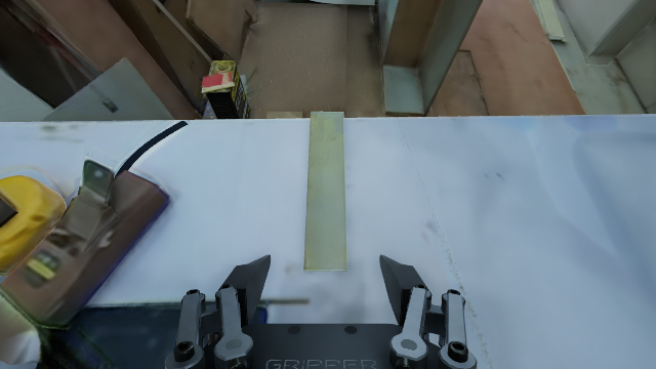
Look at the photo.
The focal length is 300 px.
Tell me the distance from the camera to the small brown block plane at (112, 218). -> Approximately 7.9 inches.
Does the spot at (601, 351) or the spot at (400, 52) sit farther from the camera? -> The spot at (400, 52), I'd say.
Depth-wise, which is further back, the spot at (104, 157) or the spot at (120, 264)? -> I'd go with the spot at (104, 157).
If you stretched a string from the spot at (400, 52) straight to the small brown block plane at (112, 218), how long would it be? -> About 54.0 inches apart.
